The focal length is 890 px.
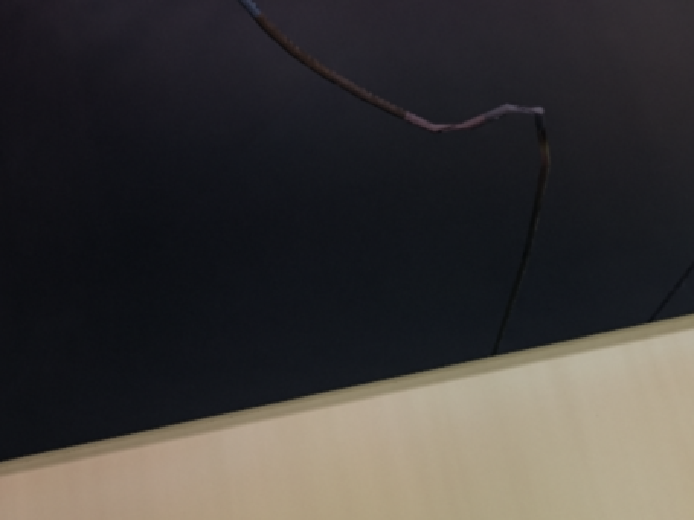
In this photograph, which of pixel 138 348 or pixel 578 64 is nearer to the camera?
pixel 138 348

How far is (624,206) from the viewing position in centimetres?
104.9

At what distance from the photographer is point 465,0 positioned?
1182 millimetres

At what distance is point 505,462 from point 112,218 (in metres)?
0.898

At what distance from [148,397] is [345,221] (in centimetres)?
28.8

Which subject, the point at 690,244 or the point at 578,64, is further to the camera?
the point at 578,64

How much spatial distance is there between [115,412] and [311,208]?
308mm

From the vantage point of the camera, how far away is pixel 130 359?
3.319ft

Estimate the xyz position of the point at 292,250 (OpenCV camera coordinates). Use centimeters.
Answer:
(-6.0, -1.1, 105.1)

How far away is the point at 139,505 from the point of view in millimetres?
245

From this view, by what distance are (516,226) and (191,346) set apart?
1.285ft

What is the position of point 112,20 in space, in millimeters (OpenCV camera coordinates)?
(-290, -303, 1192)

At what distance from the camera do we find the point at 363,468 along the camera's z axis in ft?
0.801

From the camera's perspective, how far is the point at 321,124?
1.116 m

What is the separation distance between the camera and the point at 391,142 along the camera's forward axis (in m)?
1.101

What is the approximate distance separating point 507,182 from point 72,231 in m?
0.503

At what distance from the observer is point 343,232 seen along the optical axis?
3.467 ft

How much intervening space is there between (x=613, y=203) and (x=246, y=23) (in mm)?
523

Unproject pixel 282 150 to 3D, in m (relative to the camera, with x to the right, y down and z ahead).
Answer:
(-0.074, -0.133, 1.105)

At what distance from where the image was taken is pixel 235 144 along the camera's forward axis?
1.111 metres
